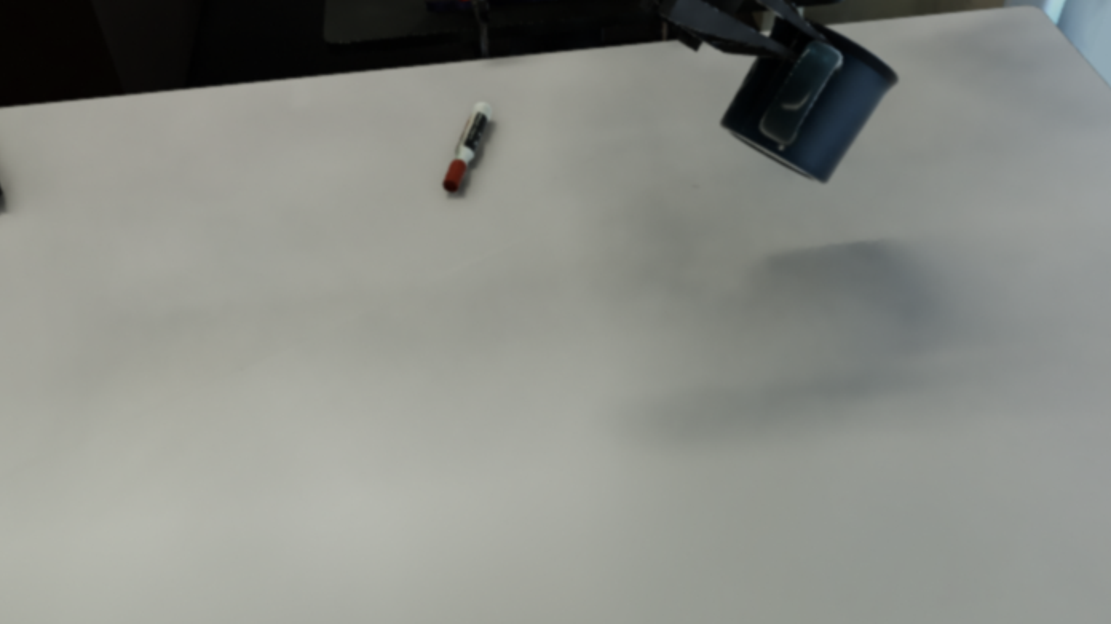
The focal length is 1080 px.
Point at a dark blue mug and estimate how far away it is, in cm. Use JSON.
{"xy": [782, 115], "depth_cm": 75.2}
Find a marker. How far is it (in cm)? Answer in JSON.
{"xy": [466, 150], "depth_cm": 99.5}
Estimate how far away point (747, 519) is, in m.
0.720
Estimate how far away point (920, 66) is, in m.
1.080
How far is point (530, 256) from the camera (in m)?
0.913
